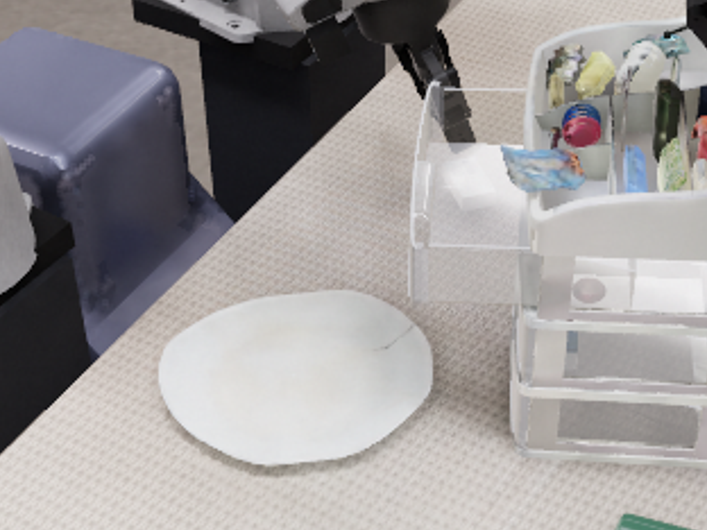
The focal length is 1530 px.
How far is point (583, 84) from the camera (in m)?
1.047
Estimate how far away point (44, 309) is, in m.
1.314
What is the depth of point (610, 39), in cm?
108.5
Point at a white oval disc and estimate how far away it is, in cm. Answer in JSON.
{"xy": [223, 381], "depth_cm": 118.3}
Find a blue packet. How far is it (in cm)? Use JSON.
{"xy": [520, 164], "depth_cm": 98.4}
